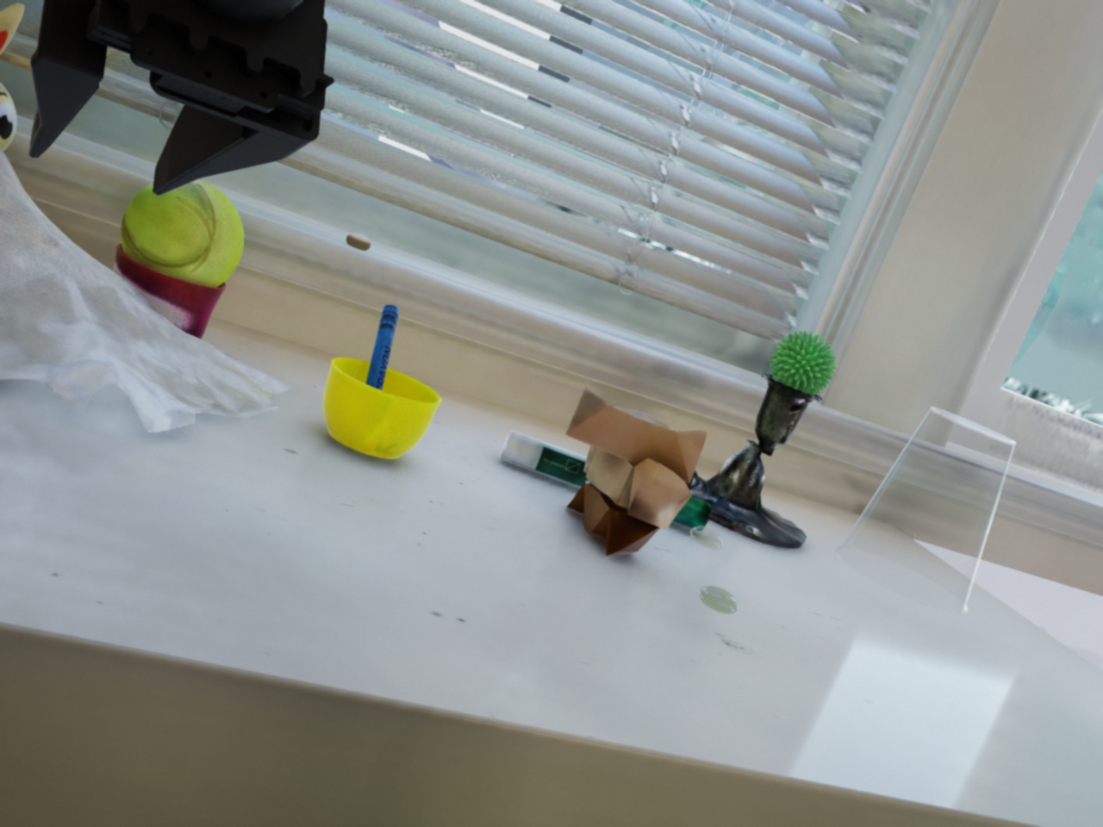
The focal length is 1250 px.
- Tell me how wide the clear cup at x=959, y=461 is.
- Probably around 0.069m.
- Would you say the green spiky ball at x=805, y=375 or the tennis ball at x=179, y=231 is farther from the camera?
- the green spiky ball
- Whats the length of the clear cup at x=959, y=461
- It's about 0.112m long.
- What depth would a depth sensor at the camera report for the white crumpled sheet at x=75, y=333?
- It's about 0.539m away.
